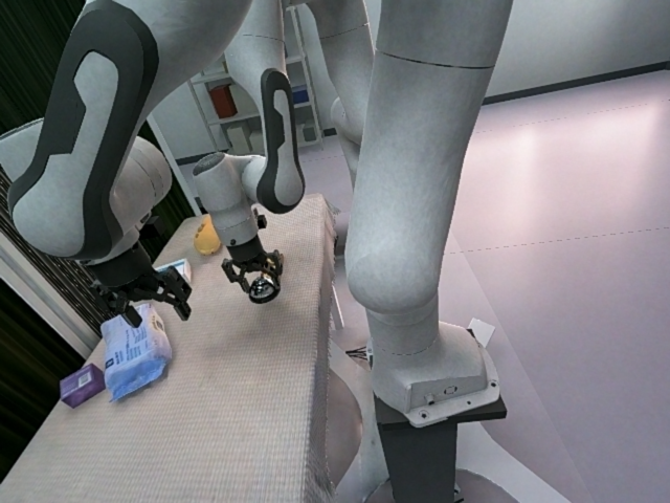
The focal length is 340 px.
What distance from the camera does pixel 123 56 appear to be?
254 millimetres

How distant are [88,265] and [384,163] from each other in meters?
0.435

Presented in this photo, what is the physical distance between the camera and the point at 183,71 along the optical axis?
0.292 m

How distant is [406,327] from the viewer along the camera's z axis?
18.32 inches

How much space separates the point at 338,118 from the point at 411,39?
0.596m

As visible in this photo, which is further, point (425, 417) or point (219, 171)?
point (219, 171)

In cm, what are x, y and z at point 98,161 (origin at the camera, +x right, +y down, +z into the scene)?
(-20.5, -7.8, 29.3)

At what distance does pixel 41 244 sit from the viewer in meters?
0.326

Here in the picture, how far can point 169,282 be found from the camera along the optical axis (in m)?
0.522

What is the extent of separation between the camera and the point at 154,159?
1.356 ft

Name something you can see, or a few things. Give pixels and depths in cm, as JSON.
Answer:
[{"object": "tissue pack", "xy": [146, 347], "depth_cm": 75.9}, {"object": "dark purple box", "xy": [85, 390], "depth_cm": 73.5}, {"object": "silver service bell", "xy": [259, 294], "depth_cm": 82.2}]

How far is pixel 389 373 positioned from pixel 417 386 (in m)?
0.045

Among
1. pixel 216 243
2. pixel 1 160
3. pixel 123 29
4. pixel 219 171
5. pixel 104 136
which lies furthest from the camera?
pixel 216 243

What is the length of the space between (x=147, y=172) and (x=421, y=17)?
1.088ft

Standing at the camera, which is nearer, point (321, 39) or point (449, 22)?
point (449, 22)

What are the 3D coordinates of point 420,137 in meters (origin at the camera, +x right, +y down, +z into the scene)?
(0.077, -0.103, 0.304)

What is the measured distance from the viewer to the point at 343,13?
0.661 m

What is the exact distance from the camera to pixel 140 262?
504 mm
